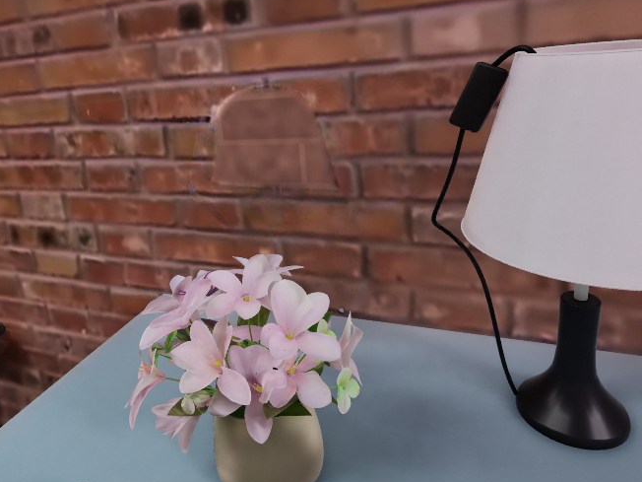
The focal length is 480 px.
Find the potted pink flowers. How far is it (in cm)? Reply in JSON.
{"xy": [289, 457], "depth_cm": 41.7}
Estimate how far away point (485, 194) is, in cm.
42.7
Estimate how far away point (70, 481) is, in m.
0.473
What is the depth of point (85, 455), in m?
0.502
